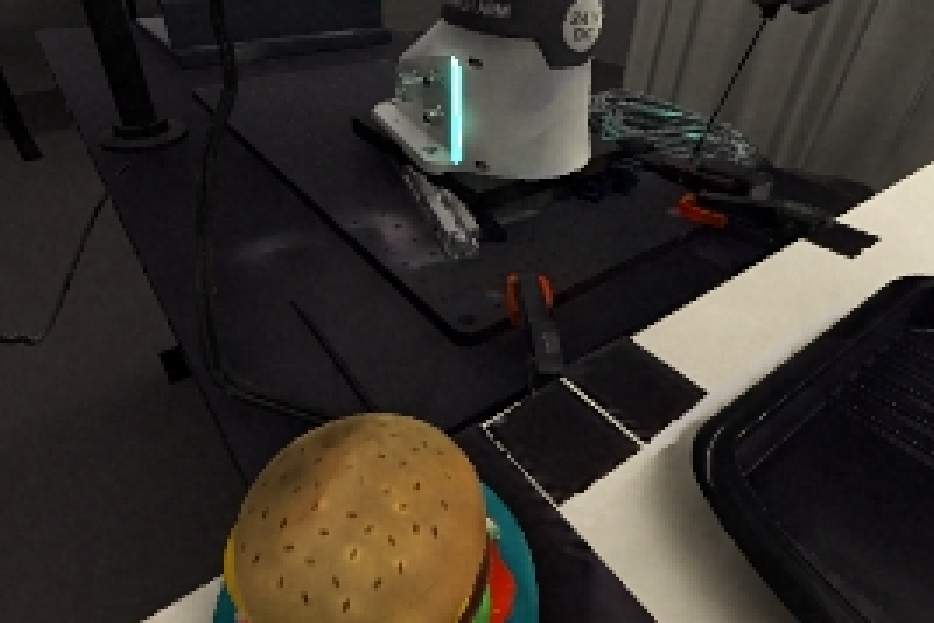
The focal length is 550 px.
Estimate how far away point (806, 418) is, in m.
0.251
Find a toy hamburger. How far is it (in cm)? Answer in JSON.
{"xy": [348, 589], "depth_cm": 12.0}
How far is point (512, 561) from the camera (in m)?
0.186
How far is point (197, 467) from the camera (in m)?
1.109
